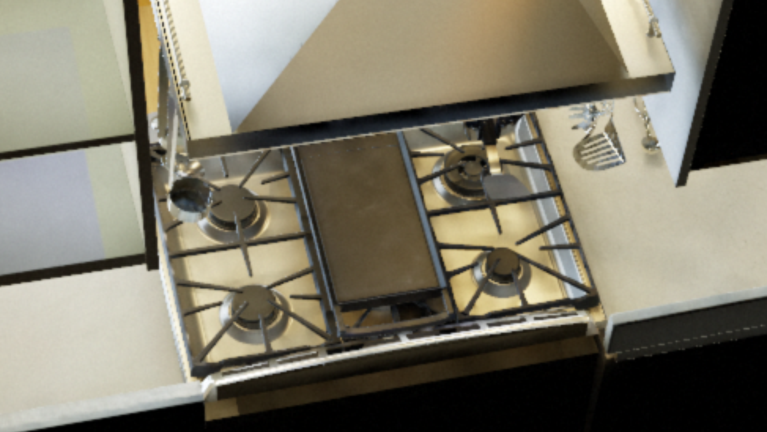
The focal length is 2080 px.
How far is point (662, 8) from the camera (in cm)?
340.6
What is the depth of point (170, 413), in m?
3.624
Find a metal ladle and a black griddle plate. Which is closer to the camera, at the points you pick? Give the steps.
Metal ladle: pixel (181, 193), depth ~ 350.4 cm
Black griddle plate: pixel (366, 194), depth ~ 395.0 cm
Compare the depths: 350.4 < 395.0
Answer: metal ladle
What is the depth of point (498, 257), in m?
3.933
